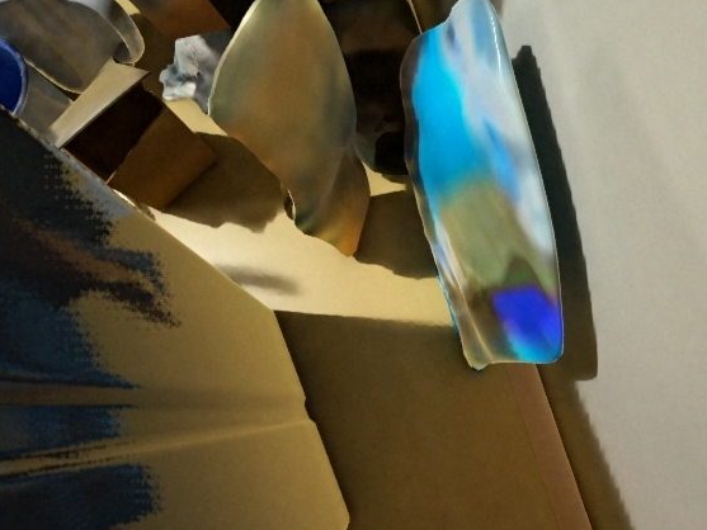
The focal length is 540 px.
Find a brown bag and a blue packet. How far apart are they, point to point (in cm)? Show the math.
Brown bag: pixel (284, 76), depth ≈ 25.2 cm
Blue packet: pixel (467, 132), depth ≈ 25.5 cm
Gap in the image plane ≈ 9.0 cm
Depth gap = 25.5 - 25.2 = 0.3 cm
Distance = √(gap in the image plane² + depth gap²) = √(9.0² + 0.3²) = 9.0 cm
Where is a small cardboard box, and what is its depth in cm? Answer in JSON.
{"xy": [151, 148], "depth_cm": 39.1}
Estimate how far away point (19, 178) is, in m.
0.152
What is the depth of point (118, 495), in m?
0.137
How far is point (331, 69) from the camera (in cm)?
29.3
